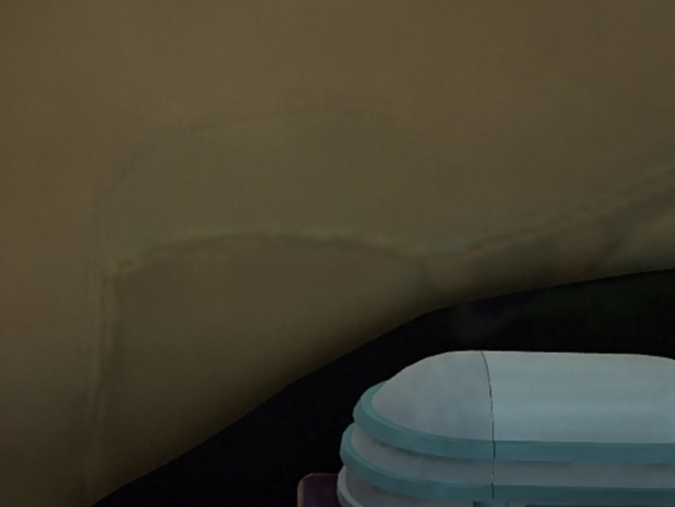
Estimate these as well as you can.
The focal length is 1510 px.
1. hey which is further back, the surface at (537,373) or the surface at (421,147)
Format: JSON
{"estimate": "surface at (421,147)"}
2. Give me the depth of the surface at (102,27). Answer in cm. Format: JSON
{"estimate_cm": 27.0}
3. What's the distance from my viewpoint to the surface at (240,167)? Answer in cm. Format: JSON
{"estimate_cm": 27.7}
